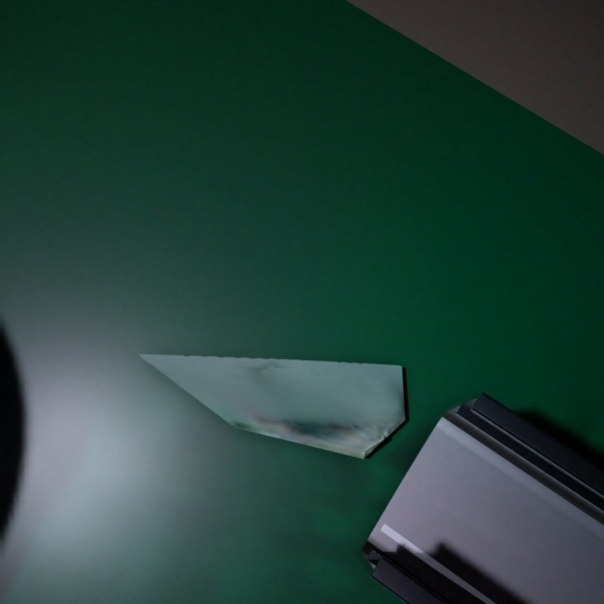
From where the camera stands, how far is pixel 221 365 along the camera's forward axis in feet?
0.754

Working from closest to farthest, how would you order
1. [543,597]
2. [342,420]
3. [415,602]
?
[415,602]
[543,597]
[342,420]

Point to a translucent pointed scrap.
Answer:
[299, 400]

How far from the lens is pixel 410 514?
0.192m

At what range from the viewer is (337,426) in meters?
0.217

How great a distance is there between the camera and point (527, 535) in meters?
0.191

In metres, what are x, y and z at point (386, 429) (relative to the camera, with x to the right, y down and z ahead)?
(0.032, 0.048, 0.219)

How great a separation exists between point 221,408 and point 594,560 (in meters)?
0.137

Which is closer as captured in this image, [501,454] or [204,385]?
[501,454]

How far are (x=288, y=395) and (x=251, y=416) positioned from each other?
0.016 meters

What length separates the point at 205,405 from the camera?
0.739 feet

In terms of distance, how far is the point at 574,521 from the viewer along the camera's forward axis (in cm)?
19.2

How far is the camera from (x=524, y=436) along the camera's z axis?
15.7 cm

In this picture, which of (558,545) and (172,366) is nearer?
(558,545)

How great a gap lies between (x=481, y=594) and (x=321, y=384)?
3.46 inches

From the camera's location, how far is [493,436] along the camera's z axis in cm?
17.7

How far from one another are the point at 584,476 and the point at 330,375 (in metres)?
0.098

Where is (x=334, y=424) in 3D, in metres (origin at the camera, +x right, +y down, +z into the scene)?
(0.012, 0.046, 0.218)
